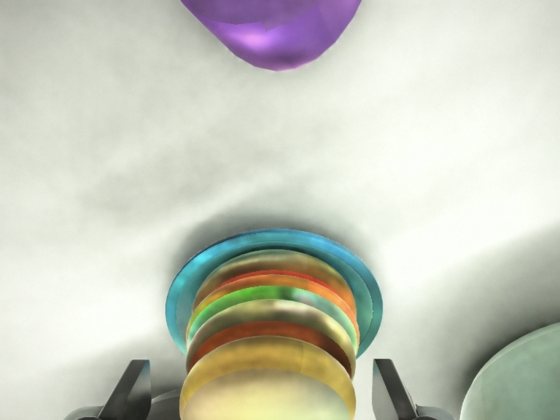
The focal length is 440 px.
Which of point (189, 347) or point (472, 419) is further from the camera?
point (472, 419)

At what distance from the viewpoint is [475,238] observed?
19.4 centimetres

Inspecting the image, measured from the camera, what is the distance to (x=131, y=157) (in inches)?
6.95

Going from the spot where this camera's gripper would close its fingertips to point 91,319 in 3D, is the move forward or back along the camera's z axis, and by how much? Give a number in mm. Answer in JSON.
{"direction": "forward", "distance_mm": 37}

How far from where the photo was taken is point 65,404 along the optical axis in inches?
10.10

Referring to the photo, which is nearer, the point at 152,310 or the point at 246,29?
the point at 246,29

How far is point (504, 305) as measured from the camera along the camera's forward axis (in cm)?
21.3

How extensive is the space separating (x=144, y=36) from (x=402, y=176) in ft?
0.364

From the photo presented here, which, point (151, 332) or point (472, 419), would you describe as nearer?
point (472, 419)

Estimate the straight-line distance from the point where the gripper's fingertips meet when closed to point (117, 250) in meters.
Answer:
0.083

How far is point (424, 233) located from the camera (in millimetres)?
193

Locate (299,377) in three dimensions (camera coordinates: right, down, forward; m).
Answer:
(0.006, 0.054, 0.142)

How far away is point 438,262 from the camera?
0.201 meters

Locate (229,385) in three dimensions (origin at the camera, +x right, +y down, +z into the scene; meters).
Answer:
(-0.016, 0.057, 0.143)

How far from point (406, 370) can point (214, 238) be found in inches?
5.09

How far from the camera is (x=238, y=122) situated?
0.553ft

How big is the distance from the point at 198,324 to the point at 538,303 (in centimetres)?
16.1

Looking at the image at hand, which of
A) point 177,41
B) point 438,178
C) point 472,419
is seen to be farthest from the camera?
point 472,419

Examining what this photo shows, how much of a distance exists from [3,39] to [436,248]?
7.42 inches

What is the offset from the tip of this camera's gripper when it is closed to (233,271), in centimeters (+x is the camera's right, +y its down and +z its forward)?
(-1.3, -3.9, -0.5)

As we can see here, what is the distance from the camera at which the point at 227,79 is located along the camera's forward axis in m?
0.160

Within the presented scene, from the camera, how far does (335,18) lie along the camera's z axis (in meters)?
0.111

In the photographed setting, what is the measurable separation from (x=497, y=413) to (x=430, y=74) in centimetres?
14.2

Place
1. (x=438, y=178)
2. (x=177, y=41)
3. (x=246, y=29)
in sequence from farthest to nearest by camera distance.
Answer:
(x=438, y=178), (x=177, y=41), (x=246, y=29)

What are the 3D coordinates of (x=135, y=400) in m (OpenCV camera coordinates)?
(-0.050, 0.066, 0.153)

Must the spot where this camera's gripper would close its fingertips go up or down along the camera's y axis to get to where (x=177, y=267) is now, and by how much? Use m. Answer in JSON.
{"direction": "up", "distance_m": 0.038}

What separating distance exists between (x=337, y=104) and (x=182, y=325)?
12.1 cm
